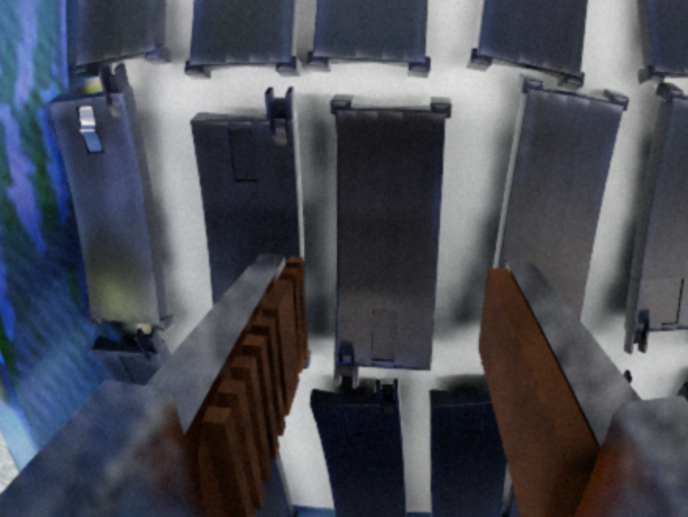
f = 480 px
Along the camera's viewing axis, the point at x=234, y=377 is 4.4cm out.
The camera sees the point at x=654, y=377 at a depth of 10.3cm.
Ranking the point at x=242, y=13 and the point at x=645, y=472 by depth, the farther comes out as the point at x=242, y=13.
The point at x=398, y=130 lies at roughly 8.1cm from the camera.
